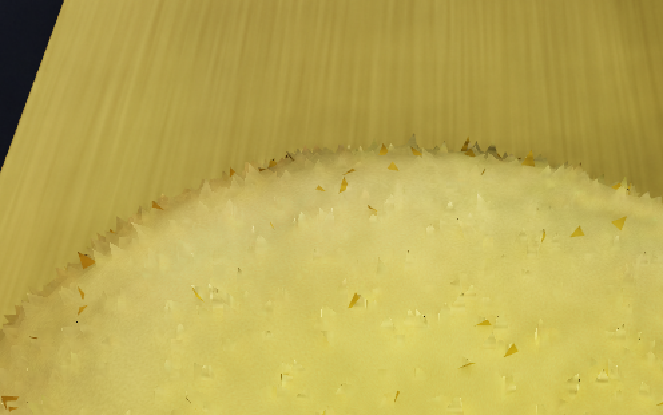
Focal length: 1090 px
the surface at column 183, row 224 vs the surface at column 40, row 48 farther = the surface at column 40, row 48
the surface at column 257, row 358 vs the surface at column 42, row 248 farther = the surface at column 42, row 248
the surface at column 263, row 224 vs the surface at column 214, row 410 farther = the surface at column 263, row 224
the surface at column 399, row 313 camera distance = 0.132 m
